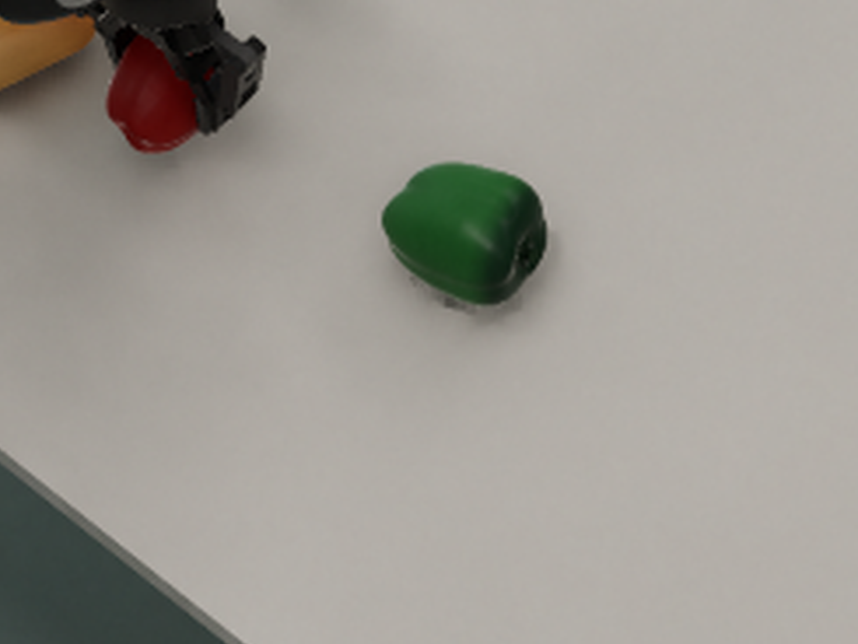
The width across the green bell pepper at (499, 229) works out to 0.1 m.
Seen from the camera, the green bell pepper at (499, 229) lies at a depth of 1.7 m.
